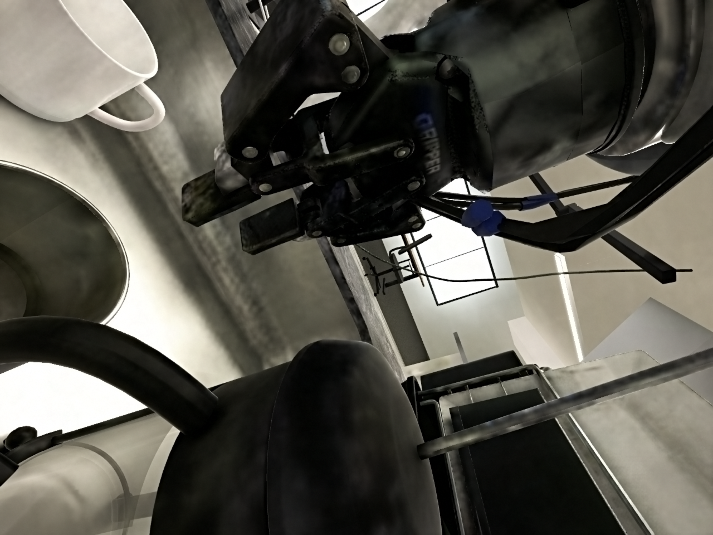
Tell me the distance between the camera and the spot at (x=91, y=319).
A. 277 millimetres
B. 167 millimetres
B
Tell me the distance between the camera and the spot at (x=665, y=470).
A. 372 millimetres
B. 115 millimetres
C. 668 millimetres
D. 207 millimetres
D
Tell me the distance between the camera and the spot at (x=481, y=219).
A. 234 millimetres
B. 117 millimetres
B
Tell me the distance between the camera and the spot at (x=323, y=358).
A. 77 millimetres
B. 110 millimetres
B
